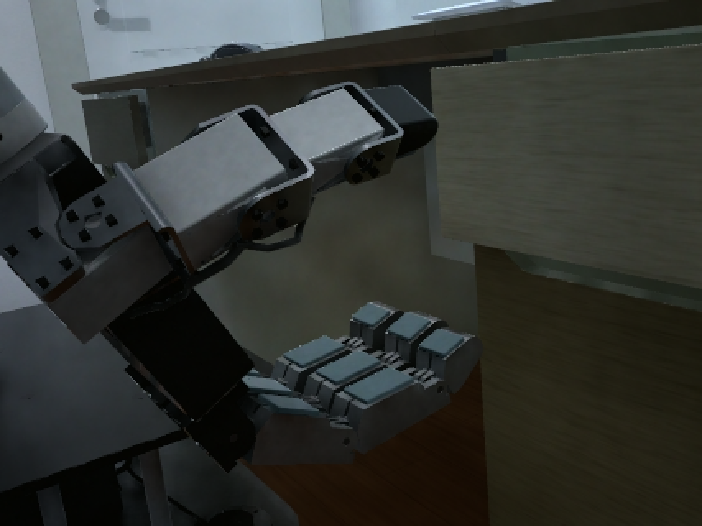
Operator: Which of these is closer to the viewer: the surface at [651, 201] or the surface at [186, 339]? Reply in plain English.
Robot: Of the surface at [651, 201] and the surface at [186, 339], the lower depth value goes to the surface at [186, 339].
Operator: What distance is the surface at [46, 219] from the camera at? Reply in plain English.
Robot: The surface at [46, 219] is at a depth of 0.235 meters.
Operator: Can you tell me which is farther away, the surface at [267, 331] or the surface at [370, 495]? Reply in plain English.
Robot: Of the two, the surface at [267, 331] and the surface at [370, 495], the farther is the surface at [267, 331].
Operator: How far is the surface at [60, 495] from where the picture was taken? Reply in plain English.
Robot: The distance between the lens and the surface at [60, 495] is 0.793 meters.
